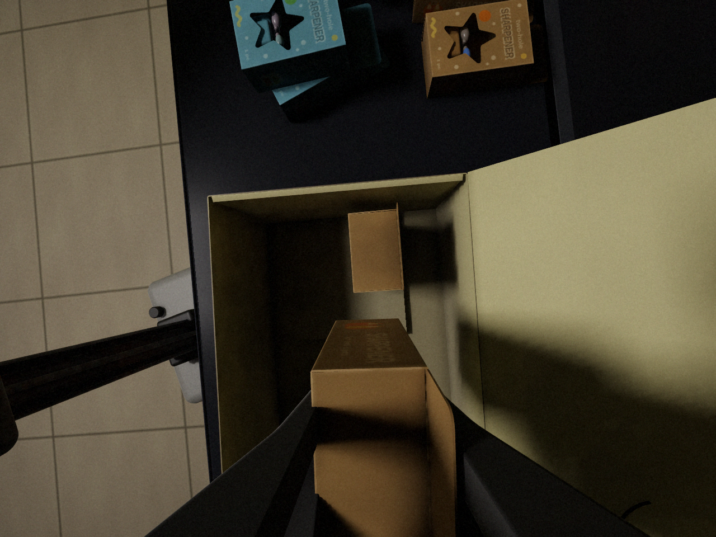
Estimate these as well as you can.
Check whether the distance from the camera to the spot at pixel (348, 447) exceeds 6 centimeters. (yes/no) Yes.
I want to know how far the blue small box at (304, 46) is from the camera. 23.1 centimeters.
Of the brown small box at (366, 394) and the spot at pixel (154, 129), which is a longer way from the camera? The spot at pixel (154, 129).
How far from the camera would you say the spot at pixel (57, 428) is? 143.1 centimeters.
